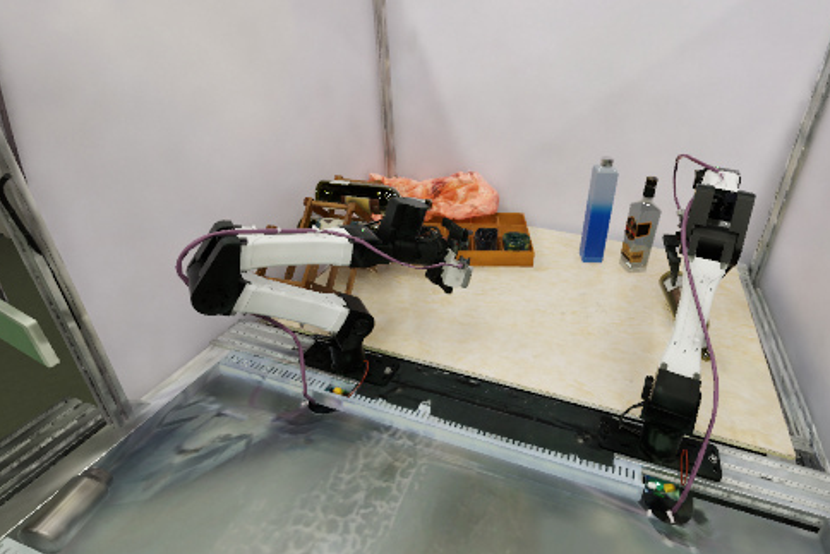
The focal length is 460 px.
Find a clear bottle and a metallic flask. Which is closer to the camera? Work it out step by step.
Clear bottle: at (633, 258), depth ~ 128.4 cm
Metallic flask: at (40, 534), depth ~ 62.4 cm
Depths: 62.4 < 128.4
Answer: metallic flask
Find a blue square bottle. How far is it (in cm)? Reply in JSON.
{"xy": [595, 225], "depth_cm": 129.3}
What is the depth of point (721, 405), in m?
0.900
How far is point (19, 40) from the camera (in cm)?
60.8
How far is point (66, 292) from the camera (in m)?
0.688
